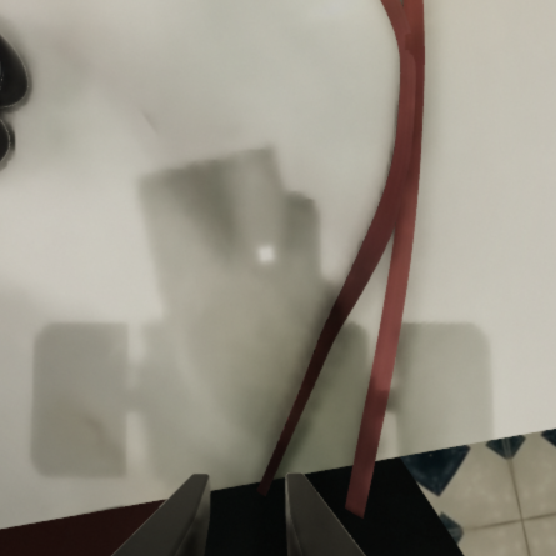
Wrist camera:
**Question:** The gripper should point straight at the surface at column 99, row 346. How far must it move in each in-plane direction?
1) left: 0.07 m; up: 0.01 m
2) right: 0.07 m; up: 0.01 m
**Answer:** 1

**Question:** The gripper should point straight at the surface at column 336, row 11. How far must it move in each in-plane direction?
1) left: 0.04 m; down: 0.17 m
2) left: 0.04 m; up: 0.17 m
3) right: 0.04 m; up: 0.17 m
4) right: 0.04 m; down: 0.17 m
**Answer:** 3

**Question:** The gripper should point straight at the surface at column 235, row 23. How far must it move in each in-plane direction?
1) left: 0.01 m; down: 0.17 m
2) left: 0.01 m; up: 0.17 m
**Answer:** 2

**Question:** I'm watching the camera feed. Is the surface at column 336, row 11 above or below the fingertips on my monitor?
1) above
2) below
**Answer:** 1

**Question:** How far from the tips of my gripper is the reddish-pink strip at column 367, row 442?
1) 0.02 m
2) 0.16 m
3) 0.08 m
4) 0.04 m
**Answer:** 3

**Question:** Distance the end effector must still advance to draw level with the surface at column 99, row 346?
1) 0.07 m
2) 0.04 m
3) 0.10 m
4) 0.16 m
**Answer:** 1

